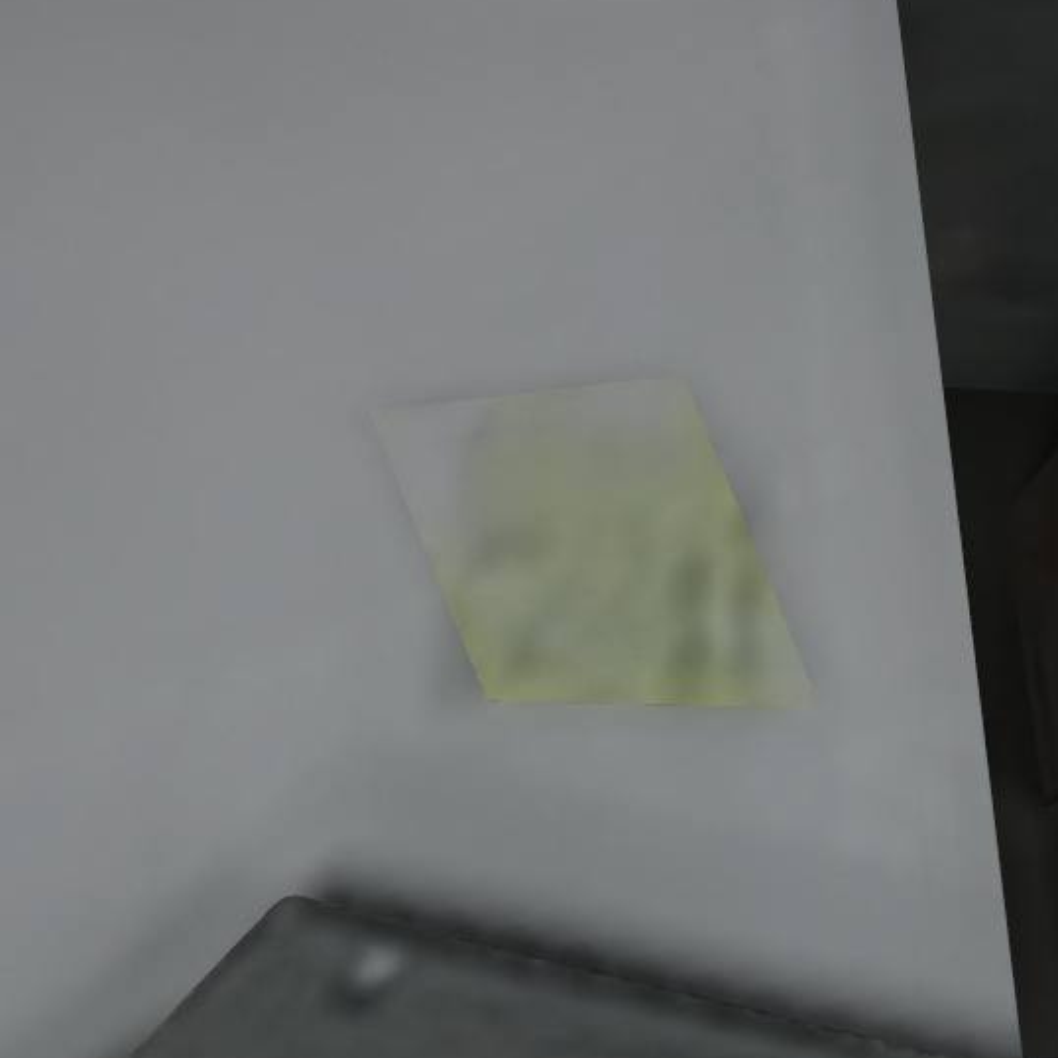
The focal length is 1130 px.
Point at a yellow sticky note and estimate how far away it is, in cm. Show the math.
Position in the image: (632, 608)
Edge pixels: (454, 617), (735, 500)
Apparent span = sqrt((735 - 454)**2 + (617 - 500)**2) = 304 px
Physical span ~ 7.2 cm
Depth = focal length * physical span / apparent span = 1130 * 7.2 / 304 = 26.8 cm
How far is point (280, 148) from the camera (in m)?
0.317
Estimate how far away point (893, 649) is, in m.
0.259
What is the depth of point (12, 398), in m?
0.274
